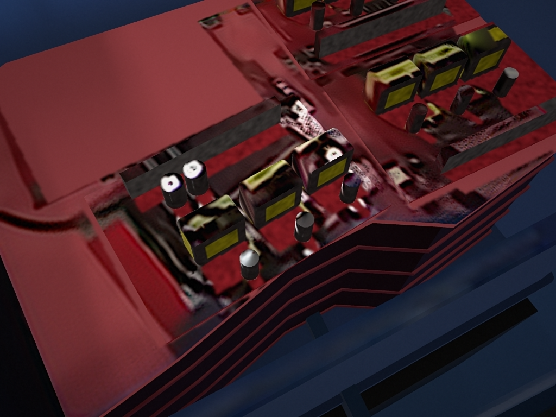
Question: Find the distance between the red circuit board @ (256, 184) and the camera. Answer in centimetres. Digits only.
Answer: 32.9

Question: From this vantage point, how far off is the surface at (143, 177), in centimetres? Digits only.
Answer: 34.3

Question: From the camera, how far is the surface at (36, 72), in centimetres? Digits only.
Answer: 41.5

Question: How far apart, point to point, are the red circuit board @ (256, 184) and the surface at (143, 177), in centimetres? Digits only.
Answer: 8.0

